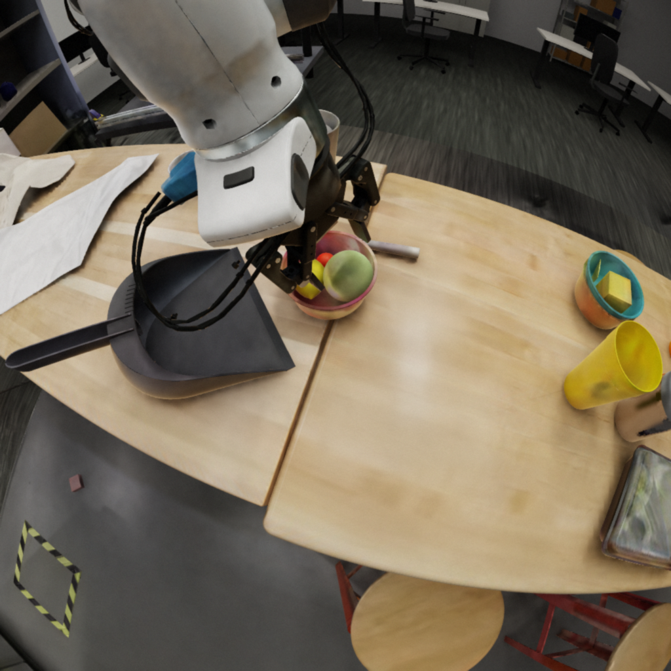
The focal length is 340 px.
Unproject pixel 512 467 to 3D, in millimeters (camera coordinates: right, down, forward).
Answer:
(211, 158, 348)

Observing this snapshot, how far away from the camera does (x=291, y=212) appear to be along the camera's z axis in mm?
169

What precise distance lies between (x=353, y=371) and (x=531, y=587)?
1.173 ft

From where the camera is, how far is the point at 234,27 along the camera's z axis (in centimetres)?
10.7

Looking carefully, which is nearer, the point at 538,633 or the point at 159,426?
the point at 159,426

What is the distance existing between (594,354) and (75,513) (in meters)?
1.981

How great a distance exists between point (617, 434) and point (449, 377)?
0.917 ft

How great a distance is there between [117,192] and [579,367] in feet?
2.755

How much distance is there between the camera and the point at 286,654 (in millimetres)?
929

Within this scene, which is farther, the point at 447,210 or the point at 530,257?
the point at 447,210

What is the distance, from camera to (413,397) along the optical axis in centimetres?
39.0

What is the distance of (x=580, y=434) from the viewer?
358 millimetres

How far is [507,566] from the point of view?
0.296m

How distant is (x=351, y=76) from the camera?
0.259m

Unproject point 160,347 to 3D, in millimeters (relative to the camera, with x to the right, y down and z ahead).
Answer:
(-237, 16, 420)

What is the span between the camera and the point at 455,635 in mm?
478

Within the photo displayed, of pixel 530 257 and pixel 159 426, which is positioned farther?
pixel 530 257
